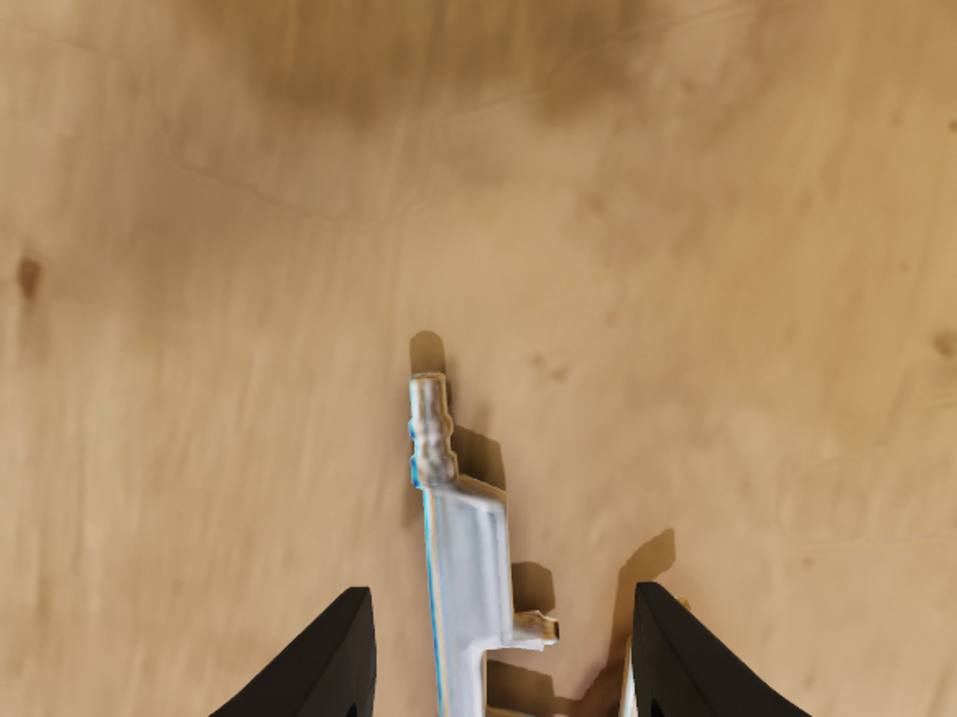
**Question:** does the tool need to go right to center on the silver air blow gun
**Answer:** no

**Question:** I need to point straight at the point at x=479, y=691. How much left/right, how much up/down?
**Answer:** left 0.7 centimeters; down 7.8 centimeters

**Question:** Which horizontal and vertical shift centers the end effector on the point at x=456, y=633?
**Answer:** left 1.2 centimeters; down 6.3 centimeters

